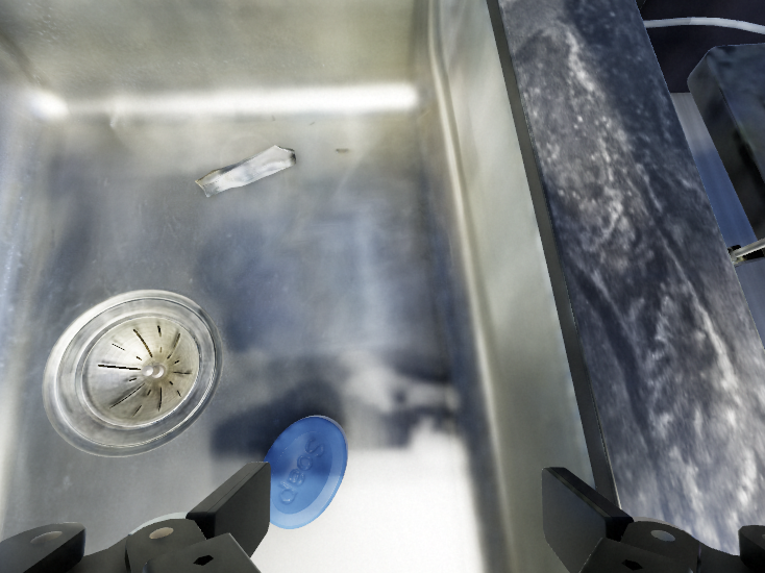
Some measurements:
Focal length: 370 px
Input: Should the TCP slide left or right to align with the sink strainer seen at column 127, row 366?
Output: left
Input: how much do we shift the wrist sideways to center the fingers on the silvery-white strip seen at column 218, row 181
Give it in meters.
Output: 0.163 to the left
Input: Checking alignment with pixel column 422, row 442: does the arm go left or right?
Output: right
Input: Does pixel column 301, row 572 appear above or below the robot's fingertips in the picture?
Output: below
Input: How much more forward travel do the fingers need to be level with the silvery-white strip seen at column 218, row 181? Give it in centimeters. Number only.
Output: 18.3
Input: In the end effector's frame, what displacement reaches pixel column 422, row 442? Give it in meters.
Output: 0.018 to the right, 0.032 down, 0.161 forward
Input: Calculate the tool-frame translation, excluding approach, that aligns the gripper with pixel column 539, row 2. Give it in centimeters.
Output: 8.3 to the right, 25.0 up
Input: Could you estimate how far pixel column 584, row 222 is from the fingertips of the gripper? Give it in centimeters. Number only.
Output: 14.5
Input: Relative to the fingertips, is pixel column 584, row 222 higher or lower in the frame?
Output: higher
